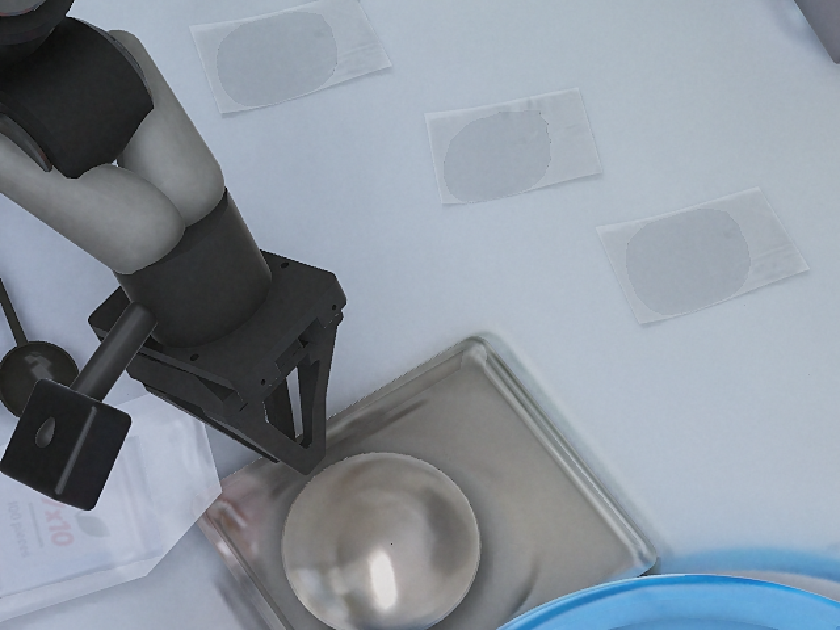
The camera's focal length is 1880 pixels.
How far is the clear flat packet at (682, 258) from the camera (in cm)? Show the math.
Physical span ~ 9.3 cm
Opposite edges: (617, 276), (786, 231)
Apparent span = sqrt((786 - 617)**2 + (276 - 231)**2) = 175 px
Depth = focal length * physical span / apparent span = 1880 * 9.3 / 175 = 99.9 cm
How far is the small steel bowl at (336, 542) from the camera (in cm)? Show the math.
Physical span ~ 9.0 cm
Opposite edges: (280, 540), (480, 540)
Apparent span = 480 - 280 = 200 px
Depth = focal length * physical span / apparent span = 1880 * 9.0 / 200 = 84.6 cm
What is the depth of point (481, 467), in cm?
89.1
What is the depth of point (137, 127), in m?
0.745
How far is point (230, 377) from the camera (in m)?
0.747
